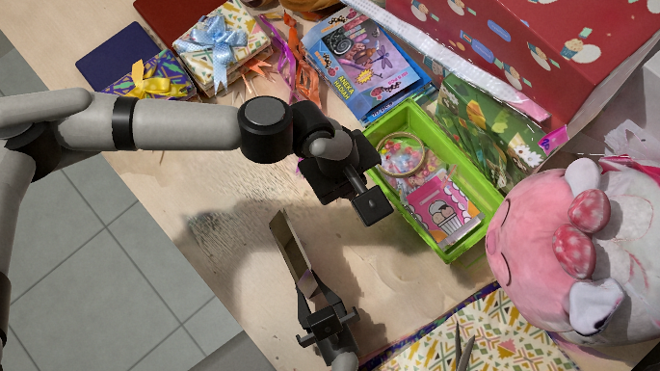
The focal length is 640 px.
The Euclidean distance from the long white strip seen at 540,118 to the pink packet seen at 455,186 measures 22 cm.
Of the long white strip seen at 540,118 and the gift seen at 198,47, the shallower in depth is the long white strip.
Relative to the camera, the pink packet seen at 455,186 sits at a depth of 111 cm.
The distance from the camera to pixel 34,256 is 198 cm.
